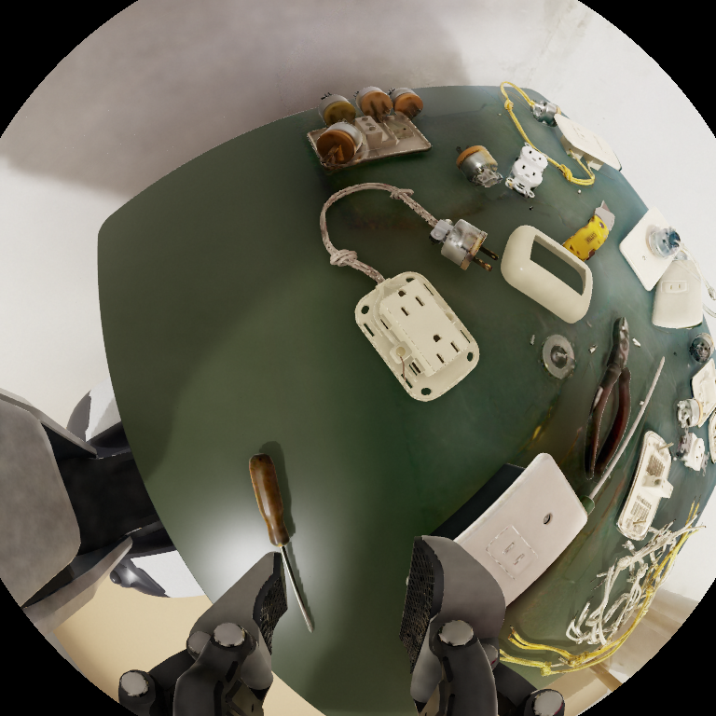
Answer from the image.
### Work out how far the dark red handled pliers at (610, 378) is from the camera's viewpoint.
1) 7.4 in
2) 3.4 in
1

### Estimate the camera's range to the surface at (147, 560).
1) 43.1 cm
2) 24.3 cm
1

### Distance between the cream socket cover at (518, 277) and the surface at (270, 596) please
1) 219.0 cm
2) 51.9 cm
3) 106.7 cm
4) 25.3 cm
4

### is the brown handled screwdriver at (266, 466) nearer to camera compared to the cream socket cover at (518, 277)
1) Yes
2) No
1

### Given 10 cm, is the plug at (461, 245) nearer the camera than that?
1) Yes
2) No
2

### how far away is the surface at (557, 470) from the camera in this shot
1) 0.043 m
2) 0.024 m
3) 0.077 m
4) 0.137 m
4

